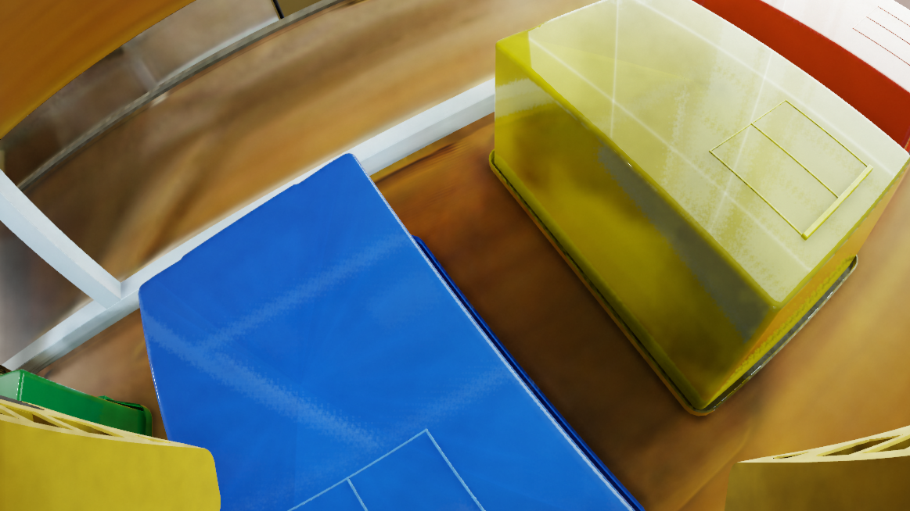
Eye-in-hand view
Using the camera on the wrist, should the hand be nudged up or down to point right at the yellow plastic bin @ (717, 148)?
up
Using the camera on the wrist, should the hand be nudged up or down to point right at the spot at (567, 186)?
up
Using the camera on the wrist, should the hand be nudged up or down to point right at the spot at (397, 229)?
up
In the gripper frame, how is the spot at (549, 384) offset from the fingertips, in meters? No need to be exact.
0.04 m to the right, 0.06 m down, 0.27 m forward
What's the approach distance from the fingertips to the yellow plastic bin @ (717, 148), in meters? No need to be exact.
roughly 0.19 m
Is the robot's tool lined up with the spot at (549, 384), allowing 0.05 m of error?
no
